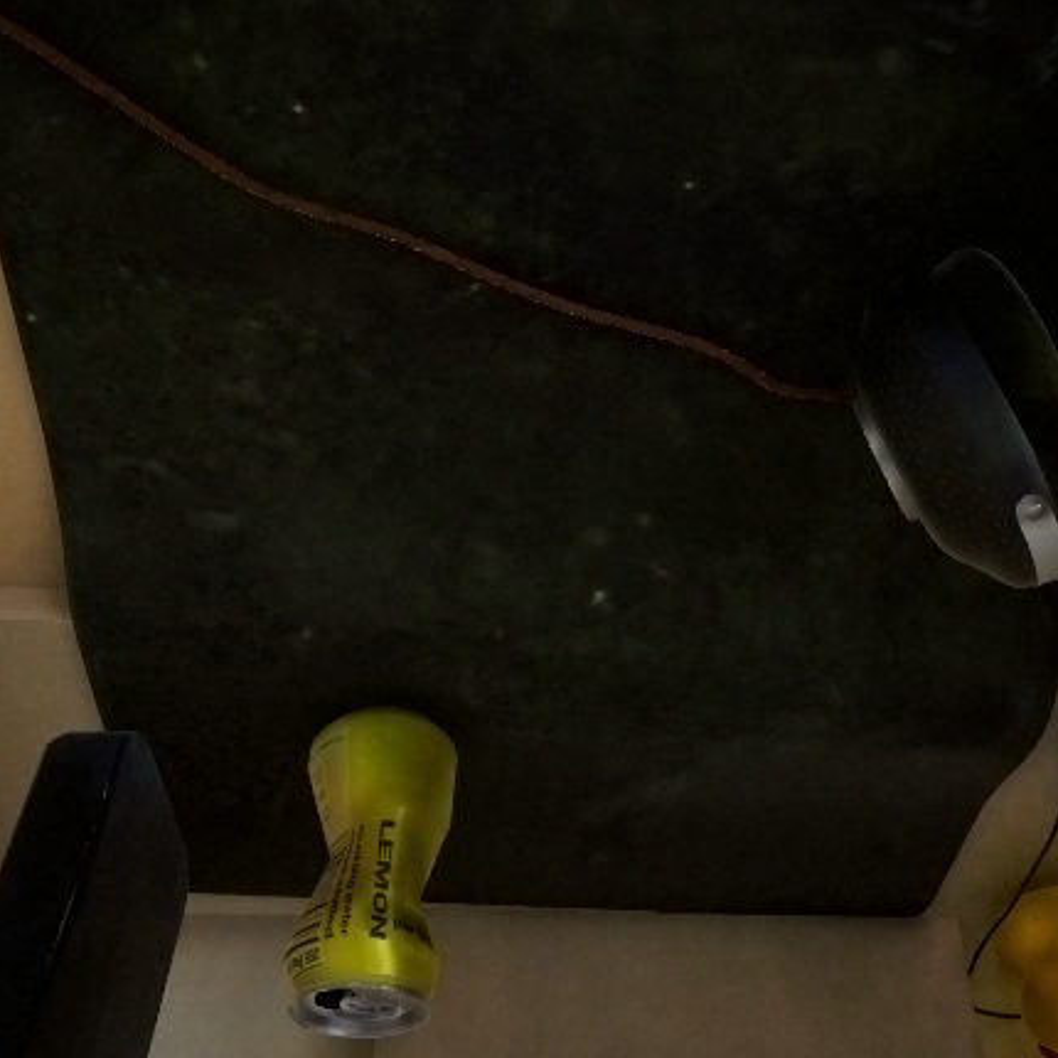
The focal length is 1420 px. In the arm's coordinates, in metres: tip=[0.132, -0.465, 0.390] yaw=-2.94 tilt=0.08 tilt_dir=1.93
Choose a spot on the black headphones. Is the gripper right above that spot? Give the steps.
Black headphones: at (955, 399)
Spot straight below the gripper: above the image
Error right in the image: about 0.091 m
Error up in the image: about -0.169 m
Image right, in the arm's axes = (cos(yaw), sin(yaw)) = (cos(-2.94), sin(-2.94)) = (-0.980, -0.200)
Image up, in the arm's axes = (-sin(yaw), cos(yaw)) = (0.200, -0.980)
Move = error right * image right + error up * image up = 0.091 * (-0.980, -0.200) + (-0.169) * (0.200, -0.980) = (-0.123, 0.147) m
Goal = tip + move = (0.132, -0.465) + (-0.123, 0.147) = (0.009, -0.318) m
Distance to move = sqrt((-0.123)^2 + 0.147^2) = 0.192 m
Lined up (within 0.02 m)? 0.192 >= 0.02, so no
